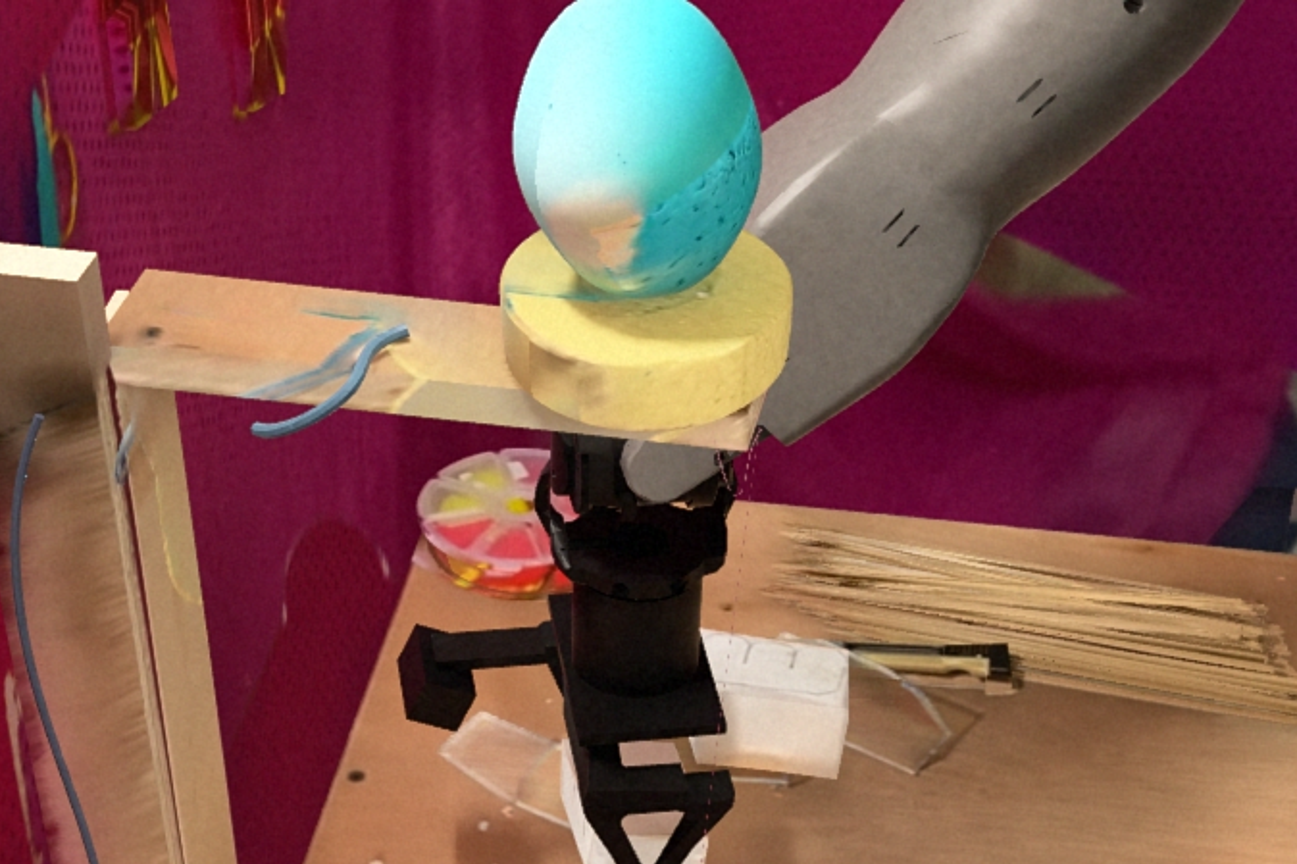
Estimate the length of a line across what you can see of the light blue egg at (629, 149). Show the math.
Real span ≈ 8.3 cm
Edges: (513, 149), (762, 149)
Apparent span = 762 - 513 = 249 px
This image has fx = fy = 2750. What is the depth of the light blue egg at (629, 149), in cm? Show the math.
Depth = focal length * real span / apparent span = 2750 * 8.3 / 249 = 91.7 cm
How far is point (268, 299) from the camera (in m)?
1.006
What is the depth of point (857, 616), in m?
1.453
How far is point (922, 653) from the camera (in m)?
1.427
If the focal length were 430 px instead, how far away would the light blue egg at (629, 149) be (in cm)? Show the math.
Depth = focal length * real span / apparent span = 430 * 8.3 / 249 = 14.3 cm
